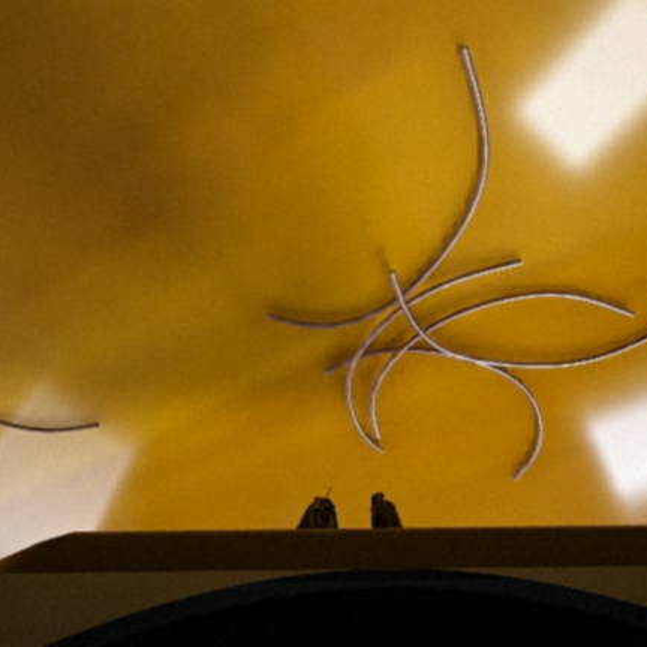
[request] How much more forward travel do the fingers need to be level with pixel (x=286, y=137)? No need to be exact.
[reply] about 4 centimeters
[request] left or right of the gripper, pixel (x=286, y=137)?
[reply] left
